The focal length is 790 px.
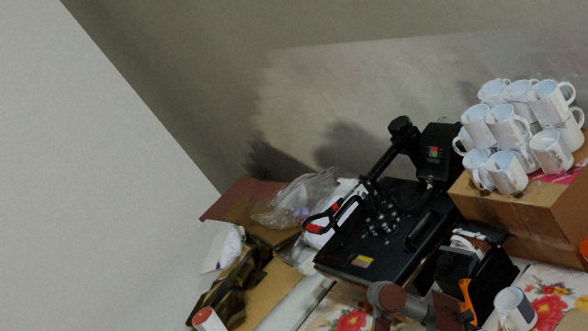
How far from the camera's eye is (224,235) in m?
3.084

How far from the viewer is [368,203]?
2606 mm

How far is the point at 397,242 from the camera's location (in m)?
2.360

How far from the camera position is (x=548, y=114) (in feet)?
6.547

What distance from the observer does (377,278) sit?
2.285m

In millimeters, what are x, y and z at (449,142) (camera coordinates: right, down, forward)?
(458, -69, 2333)

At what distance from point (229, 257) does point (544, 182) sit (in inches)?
52.70

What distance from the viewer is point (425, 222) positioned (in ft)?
7.525

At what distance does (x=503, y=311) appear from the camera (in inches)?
78.83

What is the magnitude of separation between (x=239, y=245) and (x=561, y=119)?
1.413 metres

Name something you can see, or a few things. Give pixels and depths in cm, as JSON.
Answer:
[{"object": "clear plastic bag", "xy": [290, 210], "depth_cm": 305.2}, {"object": "dark crumpled material", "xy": [255, 259], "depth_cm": 300.0}, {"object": "white crumpled material", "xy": [226, 246], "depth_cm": 299.0}, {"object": "mug", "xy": [556, 150], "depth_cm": 197.5}, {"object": "brown cardboard", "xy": [276, 276], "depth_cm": 292.9}]

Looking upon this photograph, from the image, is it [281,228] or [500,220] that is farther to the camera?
[281,228]

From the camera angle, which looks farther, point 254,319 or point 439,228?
point 254,319

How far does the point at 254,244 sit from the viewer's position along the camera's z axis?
3115 mm

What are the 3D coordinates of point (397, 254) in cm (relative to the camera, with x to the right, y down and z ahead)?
(30.2, 25.9, 231.6)

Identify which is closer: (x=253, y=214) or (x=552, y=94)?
(x=552, y=94)

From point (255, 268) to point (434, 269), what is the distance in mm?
836

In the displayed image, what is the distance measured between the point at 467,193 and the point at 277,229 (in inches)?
40.91
